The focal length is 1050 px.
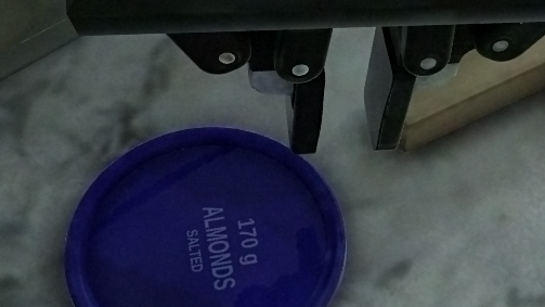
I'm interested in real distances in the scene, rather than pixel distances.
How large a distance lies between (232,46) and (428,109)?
10.8 cm

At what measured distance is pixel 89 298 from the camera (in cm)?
32.1

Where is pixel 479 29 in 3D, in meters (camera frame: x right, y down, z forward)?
(0.052, -0.031, 0.261)

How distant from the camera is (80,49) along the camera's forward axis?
38.2 cm

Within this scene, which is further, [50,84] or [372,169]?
[50,84]

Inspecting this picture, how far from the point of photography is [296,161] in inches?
13.51

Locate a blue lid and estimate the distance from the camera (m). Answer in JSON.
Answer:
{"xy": [225, 217], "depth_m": 0.337}

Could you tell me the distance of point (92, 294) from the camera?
32.4 cm

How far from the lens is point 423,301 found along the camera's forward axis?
1.054 ft

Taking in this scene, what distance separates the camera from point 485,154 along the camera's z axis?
350mm

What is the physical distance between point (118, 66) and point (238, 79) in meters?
0.043

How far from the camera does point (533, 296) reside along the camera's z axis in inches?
12.60

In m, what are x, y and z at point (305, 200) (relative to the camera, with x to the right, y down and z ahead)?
(0.010, 0.015, 0.339)

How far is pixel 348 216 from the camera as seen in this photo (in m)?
0.339

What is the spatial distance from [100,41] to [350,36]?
0.295 feet

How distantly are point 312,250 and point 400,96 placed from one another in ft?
0.230
